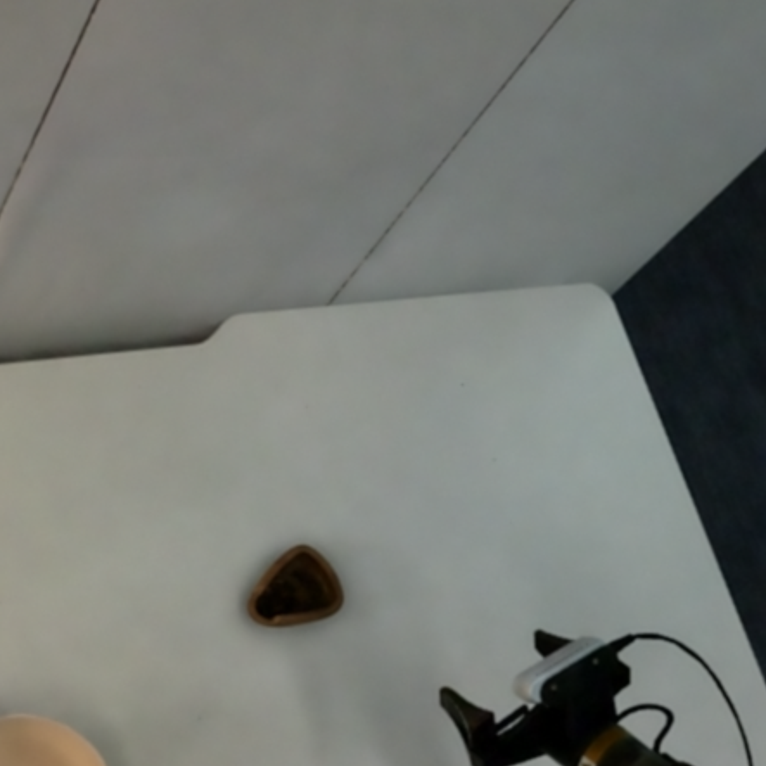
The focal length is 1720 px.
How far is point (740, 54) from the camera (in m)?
1.639
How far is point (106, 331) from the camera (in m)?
1.700
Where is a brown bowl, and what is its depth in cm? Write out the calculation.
Position in the image: (324, 609)
Endpoints: (266, 626), (329, 563)
Size in pixels = √((329 − 266)² + (626 − 563)²) = 89 px
Actual size ≈ 8.9 cm
Depth = focal length × actual size / size in pixels = 1720 × 8.9 / 89 = 172.0 cm
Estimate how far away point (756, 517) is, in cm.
305.6
